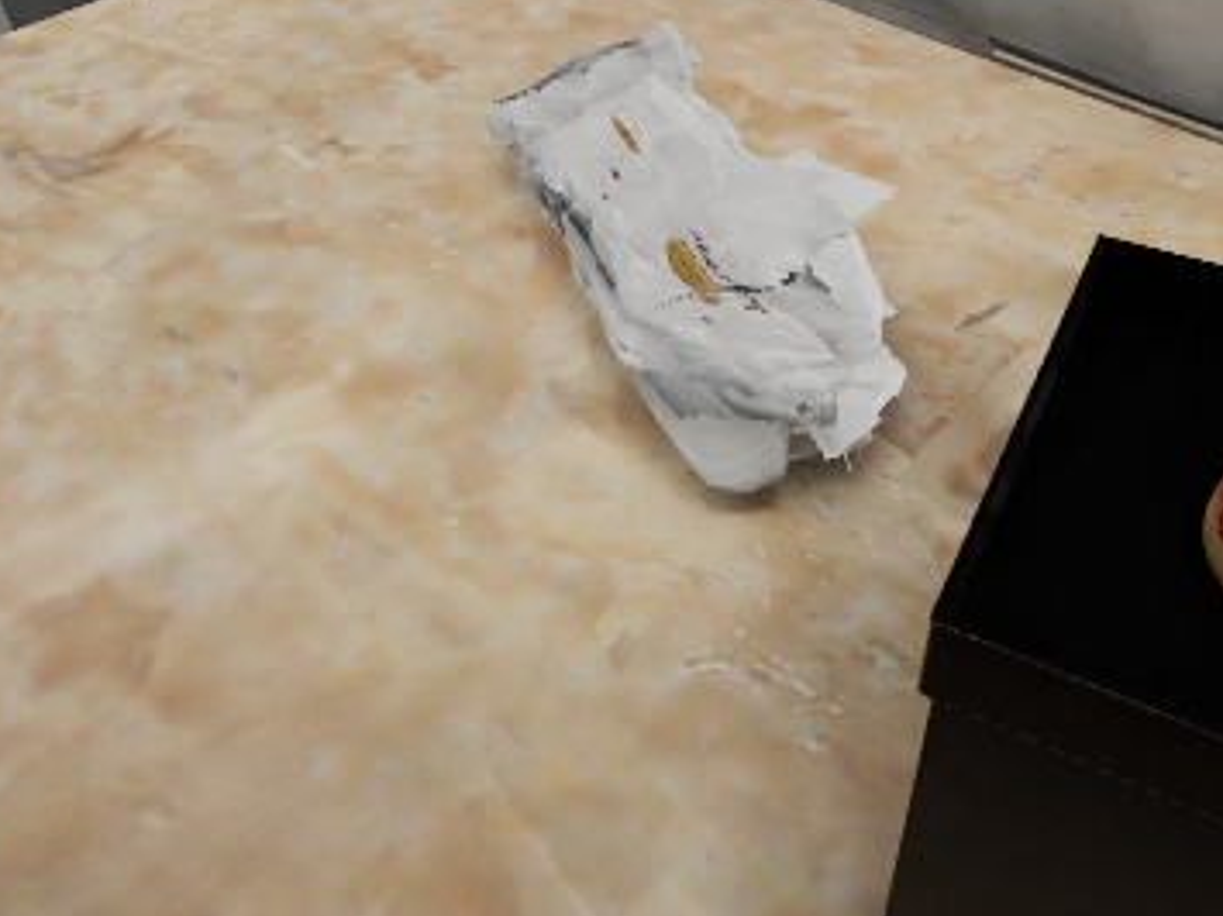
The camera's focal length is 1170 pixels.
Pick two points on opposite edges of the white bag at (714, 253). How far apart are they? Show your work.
Actual span ≈ 14.7 cm
Edge pixels: (602, 317), (855, 175)
Span in pixels = √((855 − 602)² + (317 − 175)²) = 290 px
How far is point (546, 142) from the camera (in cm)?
67.2
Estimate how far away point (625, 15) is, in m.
0.84
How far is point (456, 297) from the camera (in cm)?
61.6
